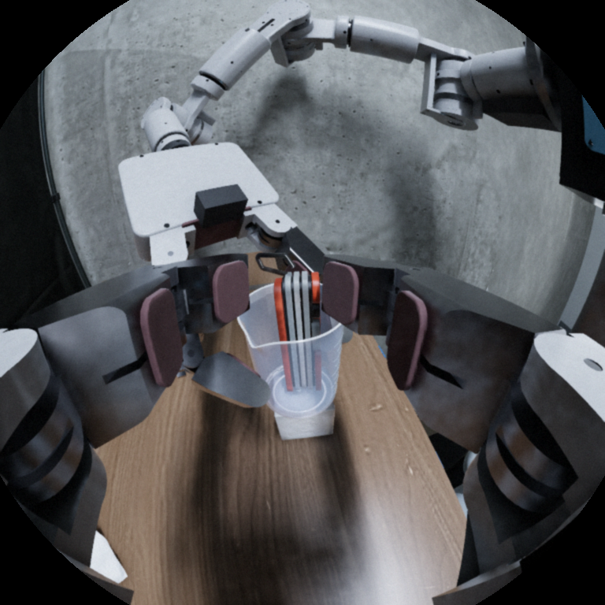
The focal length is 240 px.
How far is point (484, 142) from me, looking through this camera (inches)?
22.3
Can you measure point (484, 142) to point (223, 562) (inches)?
46.8
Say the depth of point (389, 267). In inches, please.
4.1
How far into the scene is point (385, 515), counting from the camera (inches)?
5.6
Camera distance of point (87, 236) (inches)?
21.0
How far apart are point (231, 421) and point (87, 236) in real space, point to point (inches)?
30.1
